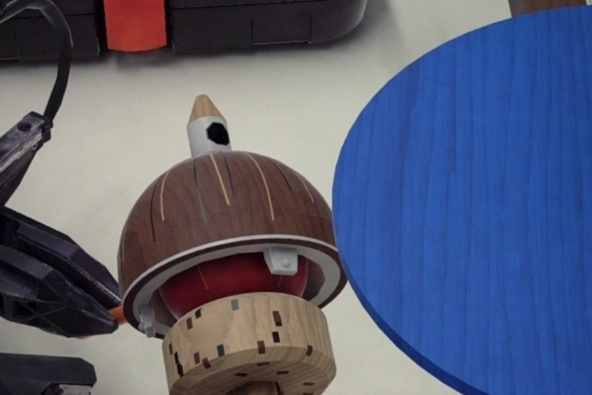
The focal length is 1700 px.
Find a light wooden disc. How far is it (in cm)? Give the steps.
Pixel: (284, 342)
Opposite edges: (165, 371), (331, 342)
Apparent size = √((331 − 165)² + (371 − 342)²) = 169 px
Actual size ≈ 4.9 cm
Distance = focal length × actual size ÷ apparent size = 1700 × 4.9 ÷ 169 = 49.3 cm
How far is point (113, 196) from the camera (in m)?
0.82
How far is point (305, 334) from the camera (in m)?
0.49
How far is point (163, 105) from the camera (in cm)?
87.1
